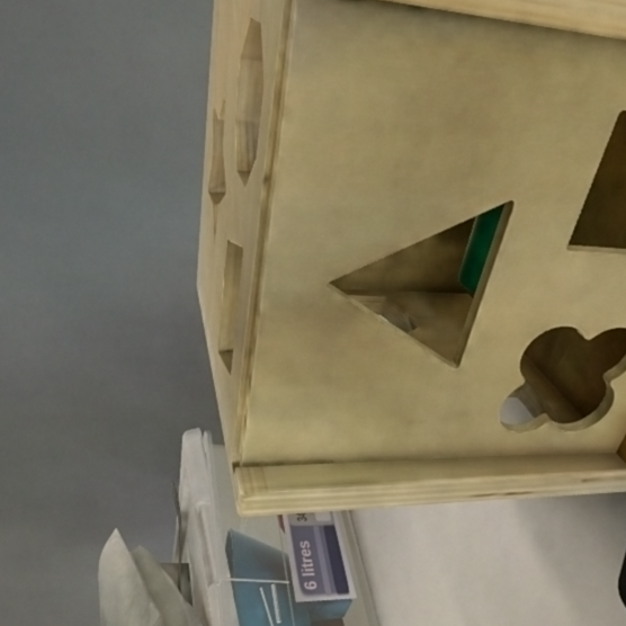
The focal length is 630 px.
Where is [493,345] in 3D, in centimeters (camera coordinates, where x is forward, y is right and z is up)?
(17.8, 5.1, -0.9)

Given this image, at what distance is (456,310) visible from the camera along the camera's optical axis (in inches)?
11.53

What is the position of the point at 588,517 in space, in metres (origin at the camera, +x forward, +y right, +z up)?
(0.239, 0.106, -0.079)

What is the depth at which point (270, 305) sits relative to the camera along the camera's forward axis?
157 mm

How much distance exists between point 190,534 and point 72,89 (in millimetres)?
414

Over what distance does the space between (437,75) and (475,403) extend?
9.5 centimetres

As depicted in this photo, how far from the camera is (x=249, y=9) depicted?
165 mm

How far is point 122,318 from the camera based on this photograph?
2.340ft

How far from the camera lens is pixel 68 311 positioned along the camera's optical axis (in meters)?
0.69

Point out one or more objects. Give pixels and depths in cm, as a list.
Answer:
- clear plastic box (289, 569): 44.1 cm
- shape sorter sliding lid (526, 112): 14.6 cm
- folded sheet (140, 615): 51.5 cm

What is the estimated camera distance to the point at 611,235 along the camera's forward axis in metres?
0.22

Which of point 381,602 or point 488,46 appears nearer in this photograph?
point 488,46

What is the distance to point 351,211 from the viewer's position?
0.489ft

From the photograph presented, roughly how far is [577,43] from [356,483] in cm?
12.2

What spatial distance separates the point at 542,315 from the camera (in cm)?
17.7

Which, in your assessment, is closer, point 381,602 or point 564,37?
point 564,37

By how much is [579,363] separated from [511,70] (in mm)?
128

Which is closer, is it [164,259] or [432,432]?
[432,432]
